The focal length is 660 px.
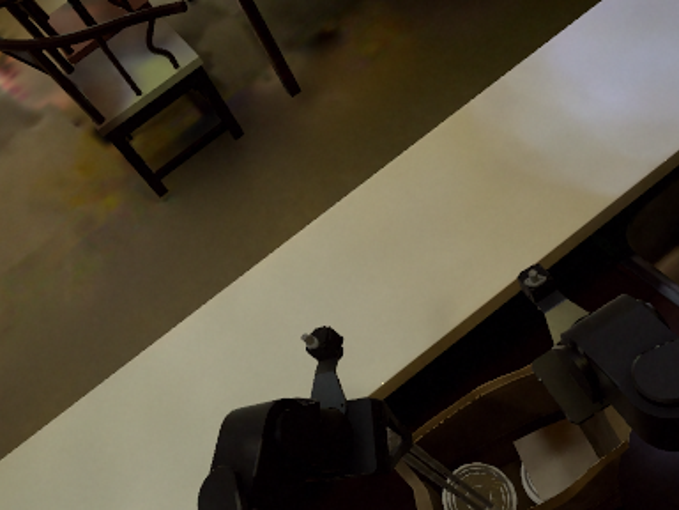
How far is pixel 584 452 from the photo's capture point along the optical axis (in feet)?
2.625

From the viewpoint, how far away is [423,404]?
1.014 m

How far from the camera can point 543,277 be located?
61.5cm

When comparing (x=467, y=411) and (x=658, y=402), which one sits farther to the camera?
(x=467, y=411)

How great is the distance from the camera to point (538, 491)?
2.611ft

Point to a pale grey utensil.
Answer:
(411, 459)

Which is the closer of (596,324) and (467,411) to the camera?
(596,324)

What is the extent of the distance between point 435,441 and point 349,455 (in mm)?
203

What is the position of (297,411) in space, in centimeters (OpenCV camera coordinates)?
(-3.4, 12.8, 53.5)

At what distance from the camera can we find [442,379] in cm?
102.6

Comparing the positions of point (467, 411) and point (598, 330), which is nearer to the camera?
point (598, 330)

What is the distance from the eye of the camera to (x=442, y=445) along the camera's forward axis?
779mm

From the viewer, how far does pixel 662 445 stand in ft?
1.578

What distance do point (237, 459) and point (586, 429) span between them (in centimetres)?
48.9

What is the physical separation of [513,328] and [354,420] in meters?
0.510

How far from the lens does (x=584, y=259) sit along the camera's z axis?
1.057m

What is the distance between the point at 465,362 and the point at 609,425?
36.3 centimetres

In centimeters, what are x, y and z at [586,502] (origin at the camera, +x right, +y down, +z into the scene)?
(26.9, 27.0, 72.3)
